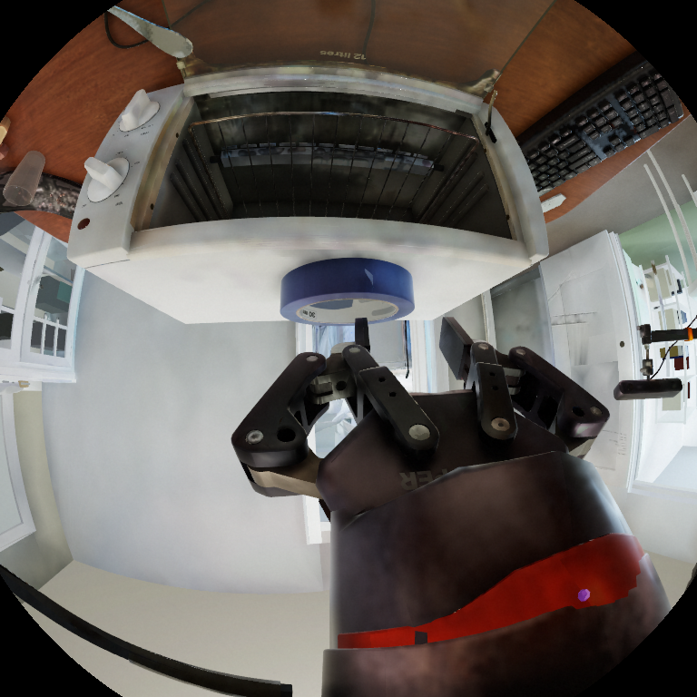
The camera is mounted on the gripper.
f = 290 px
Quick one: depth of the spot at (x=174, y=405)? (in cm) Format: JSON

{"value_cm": 152.5}

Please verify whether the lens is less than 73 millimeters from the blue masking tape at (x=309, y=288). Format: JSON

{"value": false}

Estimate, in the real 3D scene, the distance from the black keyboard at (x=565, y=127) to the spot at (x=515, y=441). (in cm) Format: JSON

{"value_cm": 35.7}

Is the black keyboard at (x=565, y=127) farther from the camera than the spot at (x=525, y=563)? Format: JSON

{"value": true}

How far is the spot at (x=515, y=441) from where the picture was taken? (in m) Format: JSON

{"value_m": 0.075}

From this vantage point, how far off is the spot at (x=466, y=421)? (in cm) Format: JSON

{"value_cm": 8.6}

